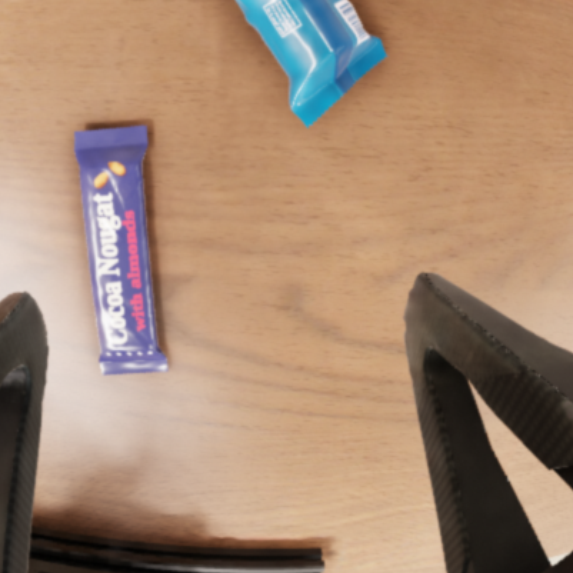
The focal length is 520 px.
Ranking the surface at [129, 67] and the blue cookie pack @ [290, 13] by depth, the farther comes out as the surface at [129, 67].
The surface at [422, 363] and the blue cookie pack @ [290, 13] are seventeen centimetres apart.
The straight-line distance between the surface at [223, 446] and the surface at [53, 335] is twelve centimetres.
